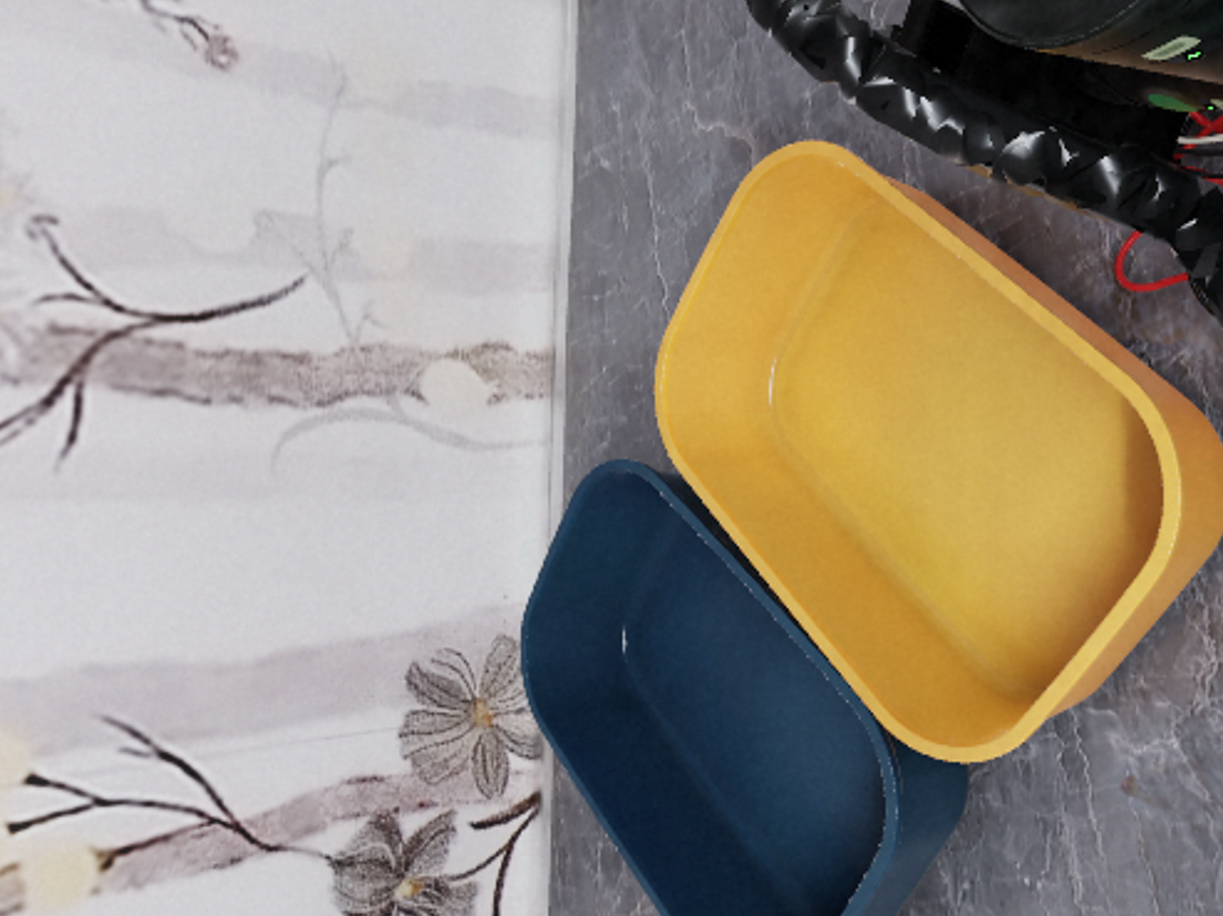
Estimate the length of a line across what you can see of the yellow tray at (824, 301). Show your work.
Physical size ≈ 16.3 cm
Opposite edges: (783, 603), (1044, 285)
Size in the image = √((1044 − 783)² + (603 − 285)²) = 411 px
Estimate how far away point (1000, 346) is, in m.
0.502
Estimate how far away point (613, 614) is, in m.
0.679
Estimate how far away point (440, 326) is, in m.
0.745
